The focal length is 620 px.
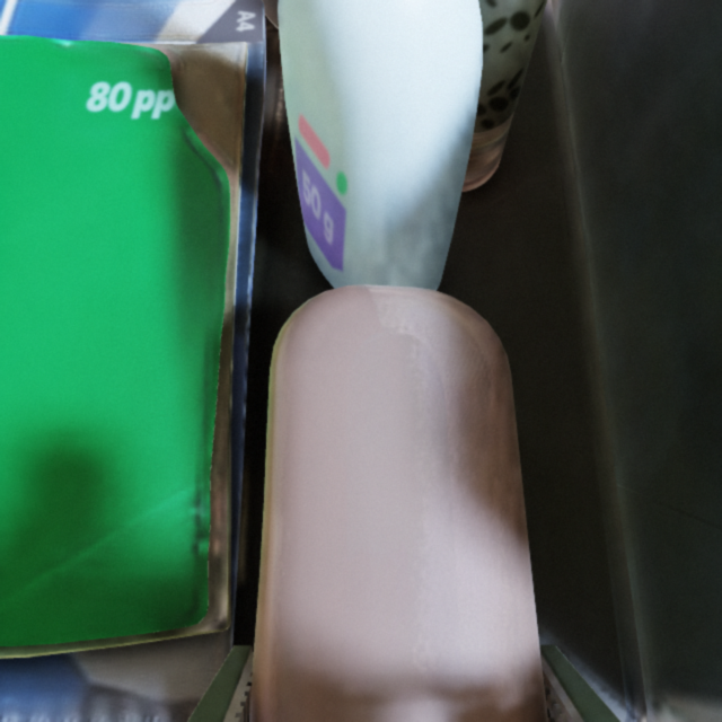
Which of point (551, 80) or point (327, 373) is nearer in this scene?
point (327, 373)

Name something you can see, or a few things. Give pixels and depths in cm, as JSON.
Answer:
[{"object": "glasses case", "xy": [410, 625], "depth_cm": 13.4}]

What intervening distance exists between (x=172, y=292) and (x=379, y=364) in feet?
0.360

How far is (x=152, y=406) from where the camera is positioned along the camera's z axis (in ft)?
0.695

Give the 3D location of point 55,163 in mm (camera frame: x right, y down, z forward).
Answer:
(-124, -81, 251)

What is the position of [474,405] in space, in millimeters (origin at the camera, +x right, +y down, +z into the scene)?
(29, 11, 155)

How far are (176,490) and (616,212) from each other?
21.6 cm

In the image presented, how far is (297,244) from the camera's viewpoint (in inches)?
11.57

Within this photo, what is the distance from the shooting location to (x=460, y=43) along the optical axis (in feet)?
0.521

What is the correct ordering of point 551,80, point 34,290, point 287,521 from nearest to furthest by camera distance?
point 287,521 < point 34,290 < point 551,80

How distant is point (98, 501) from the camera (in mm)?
198

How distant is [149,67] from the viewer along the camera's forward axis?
0.903ft

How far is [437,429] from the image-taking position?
15.1cm

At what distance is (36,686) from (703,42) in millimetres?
293

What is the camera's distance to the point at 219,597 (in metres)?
0.190

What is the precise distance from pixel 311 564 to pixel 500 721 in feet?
0.166

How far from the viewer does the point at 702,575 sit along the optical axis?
0.636 feet

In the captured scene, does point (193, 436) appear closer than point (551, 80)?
Yes
